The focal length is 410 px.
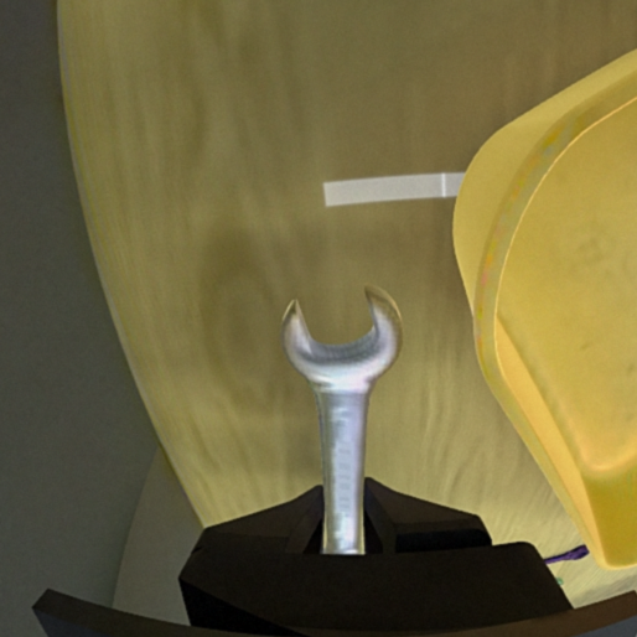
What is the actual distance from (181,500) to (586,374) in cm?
27.0

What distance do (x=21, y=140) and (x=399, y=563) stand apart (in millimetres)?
164

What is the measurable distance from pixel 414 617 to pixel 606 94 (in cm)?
10.2

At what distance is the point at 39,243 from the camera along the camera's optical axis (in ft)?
0.396

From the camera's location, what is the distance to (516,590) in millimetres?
52

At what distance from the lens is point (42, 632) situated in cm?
8.2

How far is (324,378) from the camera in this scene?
0.113 m

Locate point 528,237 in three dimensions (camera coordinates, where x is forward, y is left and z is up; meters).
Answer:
(0.139, -0.080, 0.031)

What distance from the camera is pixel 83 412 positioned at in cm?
14.2

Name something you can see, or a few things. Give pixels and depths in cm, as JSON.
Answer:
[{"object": "silver wrench", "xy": [347, 397], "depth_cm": 11.7}]

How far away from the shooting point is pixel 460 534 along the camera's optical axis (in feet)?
0.224

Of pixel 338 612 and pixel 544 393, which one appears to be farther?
pixel 544 393

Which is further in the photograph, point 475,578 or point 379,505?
point 379,505

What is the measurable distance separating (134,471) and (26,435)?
75mm

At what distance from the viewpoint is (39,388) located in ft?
0.385

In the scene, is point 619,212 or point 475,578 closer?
point 475,578

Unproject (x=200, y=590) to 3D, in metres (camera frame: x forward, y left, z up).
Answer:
(0.059, 0.022, -0.048)

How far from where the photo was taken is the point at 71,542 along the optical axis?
0.376ft
